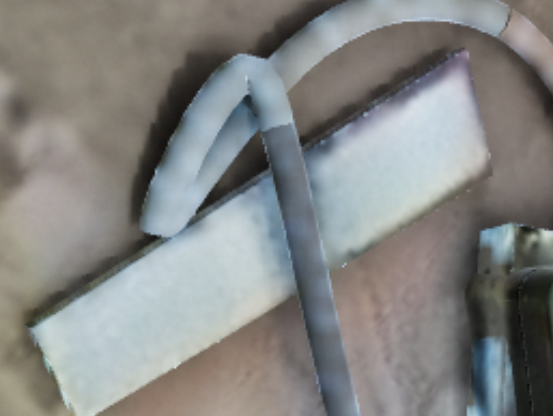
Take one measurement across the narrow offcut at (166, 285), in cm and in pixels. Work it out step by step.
Actual span ≈ 2.8 cm
Opposite edges: (144, 248), (204, 349)
Apparent span = sqrt((204 - 144)^2 + (349 - 248)^2) = 117 px
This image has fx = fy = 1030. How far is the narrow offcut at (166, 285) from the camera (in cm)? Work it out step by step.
Depth = focal length * actual span / apparent span = 1030 * 2.8 / 117 = 24.6 cm
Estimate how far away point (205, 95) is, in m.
0.241
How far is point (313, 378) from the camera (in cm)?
27.3
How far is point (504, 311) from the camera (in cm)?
27.4
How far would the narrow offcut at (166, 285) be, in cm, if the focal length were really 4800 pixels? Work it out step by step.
Depth = focal length * actual span / apparent span = 4800 * 2.8 / 117 = 114.9 cm
